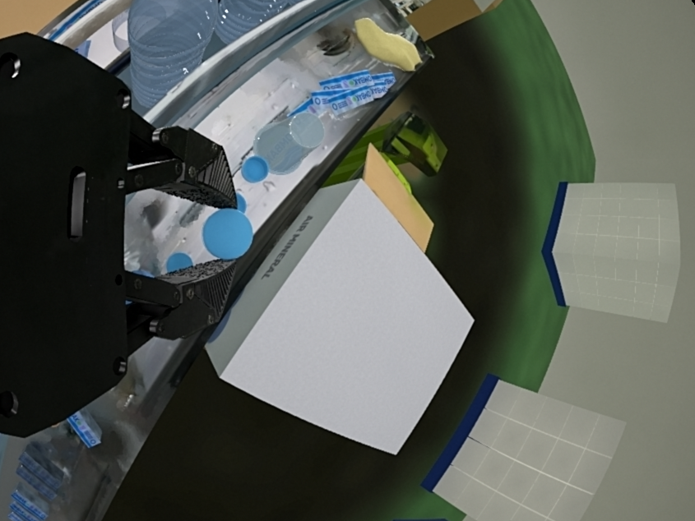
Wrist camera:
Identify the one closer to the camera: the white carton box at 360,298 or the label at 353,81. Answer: the white carton box
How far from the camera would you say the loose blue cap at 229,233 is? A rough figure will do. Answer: 18 centimeters
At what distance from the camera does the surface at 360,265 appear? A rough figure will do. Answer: 34 centimeters
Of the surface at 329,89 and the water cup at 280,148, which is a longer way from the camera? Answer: the surface at 329,89
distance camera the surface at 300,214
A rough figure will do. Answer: 40 centimeters
